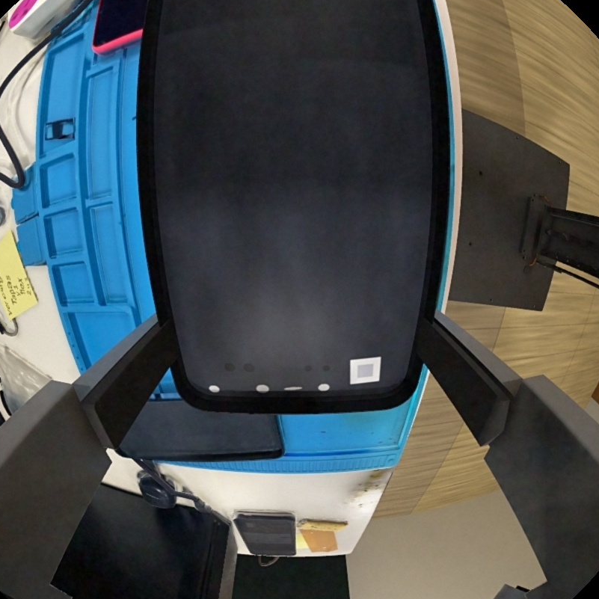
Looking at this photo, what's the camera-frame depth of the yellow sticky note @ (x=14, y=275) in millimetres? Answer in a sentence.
The distance between the lens and the yellow sticky note @ (x=14, y=275) is 168 mm.

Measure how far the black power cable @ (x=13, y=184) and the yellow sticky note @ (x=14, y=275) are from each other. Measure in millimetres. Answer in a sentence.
The direct distance between the black power cable @ (x=13, y=184) and the yellow sticky note @ (x=14, y=275) works out to 90 mm.

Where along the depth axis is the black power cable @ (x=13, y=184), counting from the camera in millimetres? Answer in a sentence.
Measured from the camera, the black power cable @ (x=13, y=184) is 130 mm away.

